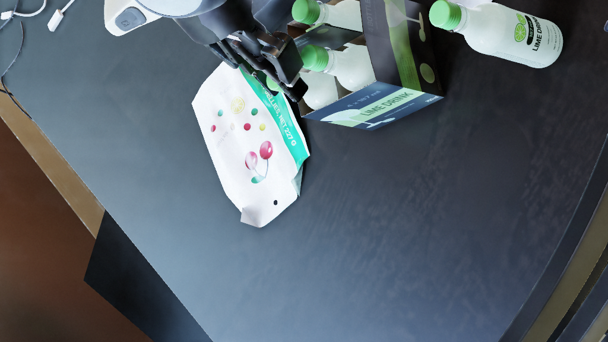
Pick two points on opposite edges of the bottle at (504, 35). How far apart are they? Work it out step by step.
True size: about 4.7 cm
Opposite edges: (498, 56), (514, 9)
Size in the image = sqrt((514 - 498)^2 + (56 - 9)^2) = 50 px
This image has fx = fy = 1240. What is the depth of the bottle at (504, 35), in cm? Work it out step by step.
Depth = focal length * true size / size in the image = 1240 * 4.7 / 50 = 116.6 cm
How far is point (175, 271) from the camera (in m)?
1.629
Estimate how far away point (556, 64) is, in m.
1.227
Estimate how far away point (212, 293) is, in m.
1.569
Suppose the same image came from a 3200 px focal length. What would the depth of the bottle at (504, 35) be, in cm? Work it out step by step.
Depth = focal length * true size / size in the image = 3200 * 4.7 / 50 = 300.8 cm
